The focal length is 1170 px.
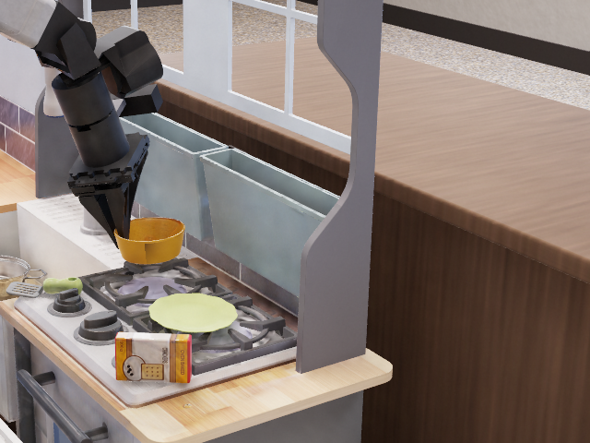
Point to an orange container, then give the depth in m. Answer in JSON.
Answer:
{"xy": [149, 233], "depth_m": 1.408}

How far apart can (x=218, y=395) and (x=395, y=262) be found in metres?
0.340

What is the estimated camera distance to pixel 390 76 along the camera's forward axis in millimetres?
1887

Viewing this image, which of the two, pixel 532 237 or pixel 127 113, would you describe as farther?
pixel 127 113

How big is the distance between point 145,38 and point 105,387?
15.86 inches

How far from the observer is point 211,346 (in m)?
1.221

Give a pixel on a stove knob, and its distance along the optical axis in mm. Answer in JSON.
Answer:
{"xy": [88, 326], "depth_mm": 1255}

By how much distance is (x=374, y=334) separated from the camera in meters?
1.484

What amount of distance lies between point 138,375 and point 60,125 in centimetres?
64.6

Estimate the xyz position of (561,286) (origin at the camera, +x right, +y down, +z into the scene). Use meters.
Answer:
(0.274, 0.067, 1.203)

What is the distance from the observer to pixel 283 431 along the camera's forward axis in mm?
1234

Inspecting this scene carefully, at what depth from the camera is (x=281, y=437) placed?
1.235 metres

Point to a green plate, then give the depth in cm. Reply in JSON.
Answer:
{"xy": [196, 312], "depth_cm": 127.8}

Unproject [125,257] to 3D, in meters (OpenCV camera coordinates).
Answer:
(-0.195, 0.041, 1.354)

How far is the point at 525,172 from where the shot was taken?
1416 millimetres

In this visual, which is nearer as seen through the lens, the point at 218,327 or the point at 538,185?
the point at 218,327

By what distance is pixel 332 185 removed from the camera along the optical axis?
1502 mm

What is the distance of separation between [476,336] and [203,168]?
38.0 centimetres

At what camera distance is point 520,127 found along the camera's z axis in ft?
5.275
